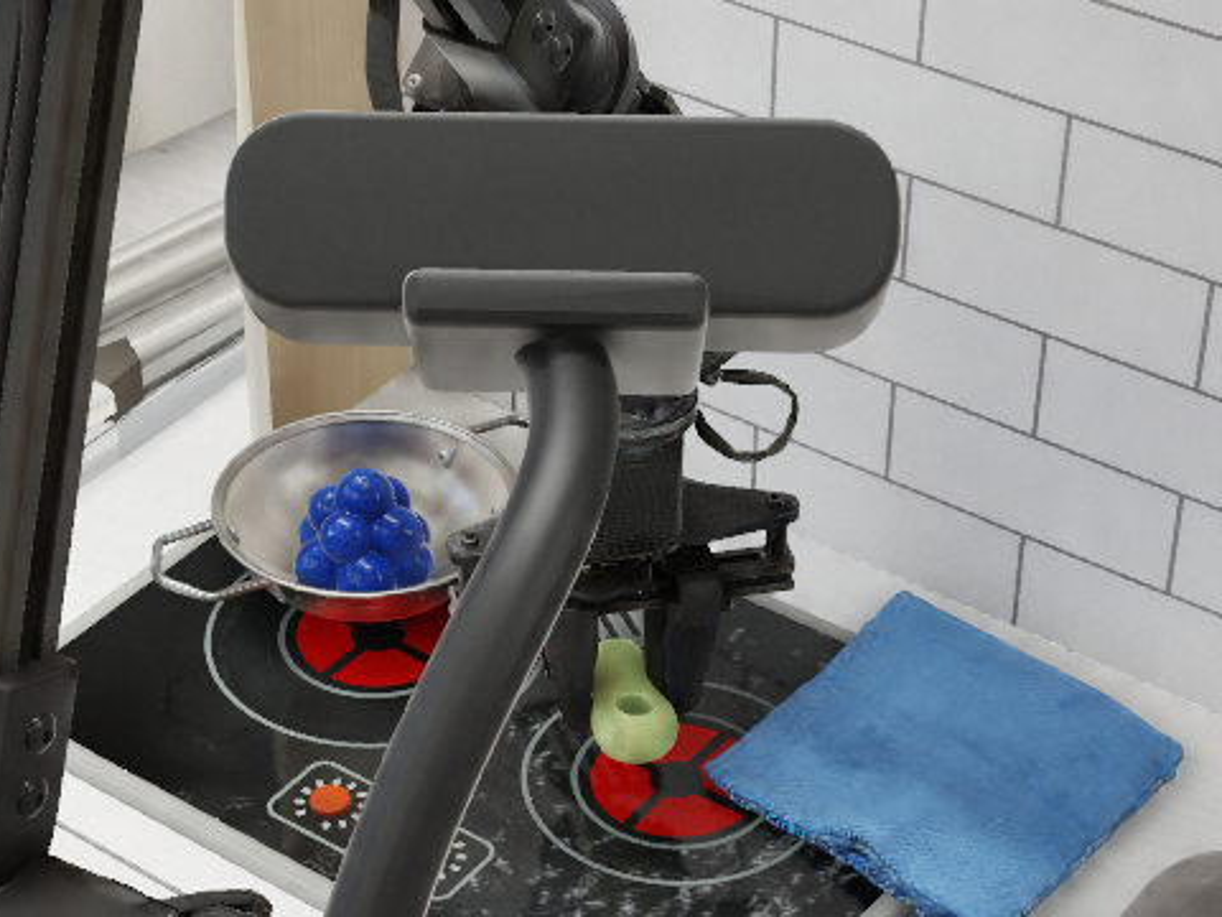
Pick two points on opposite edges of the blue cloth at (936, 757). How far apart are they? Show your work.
Physical size ≈ 10.2 cm
Edges: (810, 680), (1091, 853)
Size in pixels = √((1091 - 810)² + (853 - 680)²) = 330 px
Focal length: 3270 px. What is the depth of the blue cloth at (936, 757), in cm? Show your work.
Depth = focal length × physical size / size in pixels = 3270 × 10.2 / 330 = 101.1 cm
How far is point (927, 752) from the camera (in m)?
0.955
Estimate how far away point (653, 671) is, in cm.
94.5
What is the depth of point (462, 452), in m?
1.058
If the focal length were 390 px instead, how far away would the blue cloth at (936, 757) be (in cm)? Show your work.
Depth = focal length × physical size / size in pixels = 390 × 10.2 / 330 = 12.1 cm
